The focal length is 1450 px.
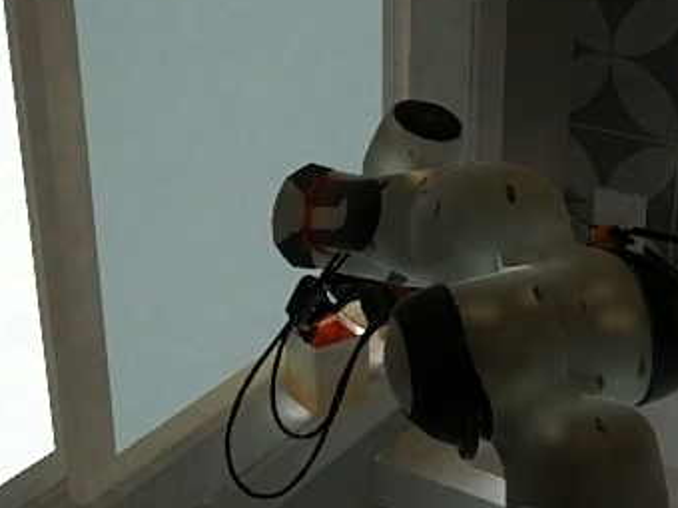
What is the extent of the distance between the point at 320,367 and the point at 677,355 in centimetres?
70.3

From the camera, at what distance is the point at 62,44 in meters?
1.295

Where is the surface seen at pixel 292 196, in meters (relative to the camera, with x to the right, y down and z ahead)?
(-0.043, -0.053, 1.332)

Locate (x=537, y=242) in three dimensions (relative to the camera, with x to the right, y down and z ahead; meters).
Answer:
(0.140, -0.008, 1.020)

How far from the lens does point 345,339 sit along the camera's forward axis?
1.637 m

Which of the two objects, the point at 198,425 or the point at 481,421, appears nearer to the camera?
the point at 481,421

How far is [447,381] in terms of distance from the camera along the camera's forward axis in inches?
37.24

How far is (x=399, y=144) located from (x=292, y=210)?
0.129 metres

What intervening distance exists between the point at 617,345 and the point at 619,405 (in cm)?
4.5

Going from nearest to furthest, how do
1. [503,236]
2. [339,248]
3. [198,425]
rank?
1. [503,236]
2. [339,248]
3. [198,425]

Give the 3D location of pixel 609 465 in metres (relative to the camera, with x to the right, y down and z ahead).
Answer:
(0.168, 0.131, 0.900)

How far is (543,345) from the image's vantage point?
0.952 metres

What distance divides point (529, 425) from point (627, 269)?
13.8 cm

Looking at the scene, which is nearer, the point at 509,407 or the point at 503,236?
the point at 509,407

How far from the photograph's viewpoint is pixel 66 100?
4.320ft

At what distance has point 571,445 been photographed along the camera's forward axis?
90.6 cm

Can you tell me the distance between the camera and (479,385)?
3.095 ft

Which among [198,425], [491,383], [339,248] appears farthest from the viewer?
[198,425]

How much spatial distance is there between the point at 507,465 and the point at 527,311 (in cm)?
10.2

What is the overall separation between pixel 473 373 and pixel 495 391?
0.019 metres

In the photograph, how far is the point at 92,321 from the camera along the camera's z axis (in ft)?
4.667

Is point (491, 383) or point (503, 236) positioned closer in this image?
point (491, 383)

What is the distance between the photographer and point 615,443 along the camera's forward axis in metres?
0.905
